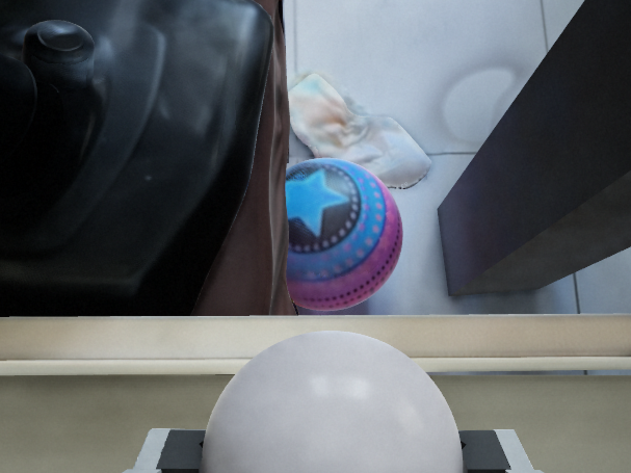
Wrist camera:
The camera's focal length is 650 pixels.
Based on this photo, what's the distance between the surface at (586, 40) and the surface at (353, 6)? Somewhere around 68.2 centimeters.
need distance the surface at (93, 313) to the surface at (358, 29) Looks like 79.0 centimeters.
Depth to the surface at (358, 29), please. Close to 109.6 centimeters.
